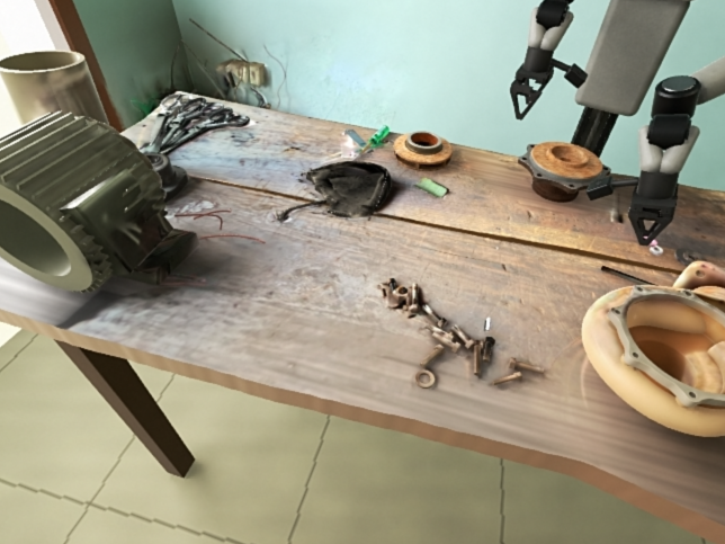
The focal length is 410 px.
From the look of it, the rusty brown rotor @ (415, 149) is 94.9 cm from the camera.
In camera coordinates, the round brown flanged hub @ (545, 165) has a depth of 83.8 cm.
Of the spot at pixel (52, 104) and the spot at pixel (691, 141), the one with the larger depth is the spot at pixel (52, 104).
How much farther the pump casing @ (707, 340) is than the spot at pixel (717, 426) from the camera: 10.4 cm.
The 3D distance between the rusty brown rotor @ (415, 149) and the pump casing @ (707, 340) comes to 65.9 cm.
From the camera's viewpoint, the farther of the spot at pixel (636, 389) and the spot at pixel (565, 149) is the spot at pixel (565, 149).
Seen from the camera, the spot at pixel (642, 87) lies at a depth of 101.2 cm.
